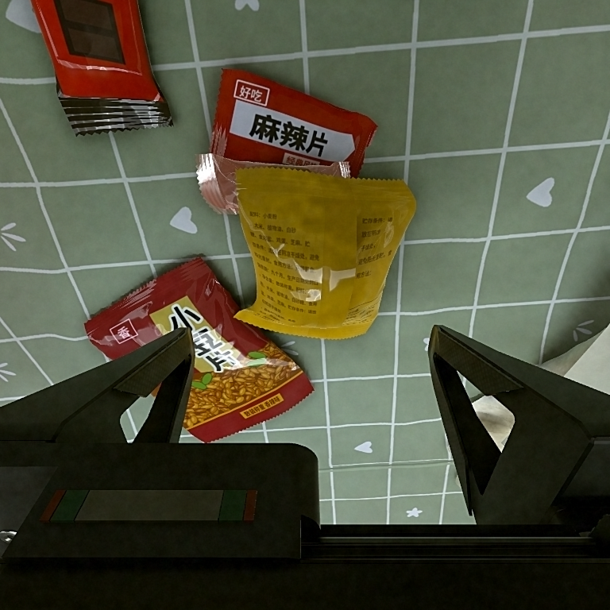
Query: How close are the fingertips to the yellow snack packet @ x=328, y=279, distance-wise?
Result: 0.040 m
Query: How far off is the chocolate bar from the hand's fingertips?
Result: 0.153 m
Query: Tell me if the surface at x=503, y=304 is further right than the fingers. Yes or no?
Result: yes
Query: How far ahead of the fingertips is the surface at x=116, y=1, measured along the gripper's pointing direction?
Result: 0.075 m
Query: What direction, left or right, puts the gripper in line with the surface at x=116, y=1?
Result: left
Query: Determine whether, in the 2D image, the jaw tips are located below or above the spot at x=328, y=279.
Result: below
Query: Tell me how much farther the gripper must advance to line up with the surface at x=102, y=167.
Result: 0.082 m
